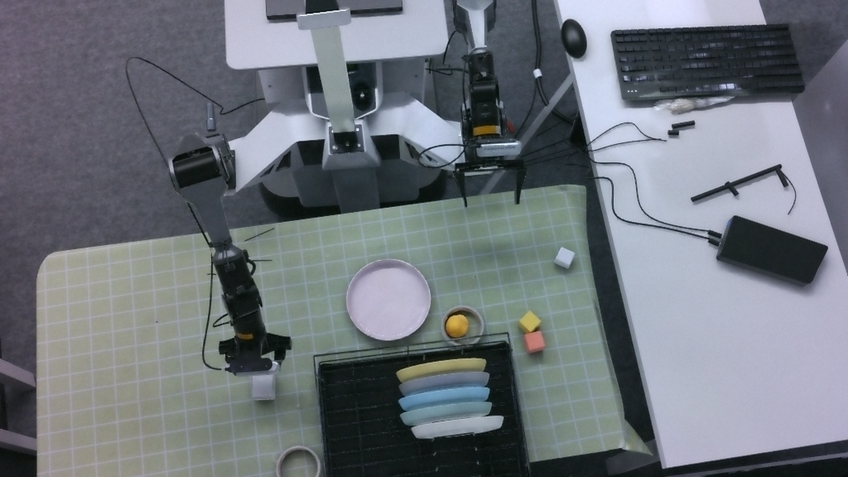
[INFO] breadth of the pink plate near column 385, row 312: 0.18m
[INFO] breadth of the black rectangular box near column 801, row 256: 0.11m
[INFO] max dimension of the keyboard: 0.44m
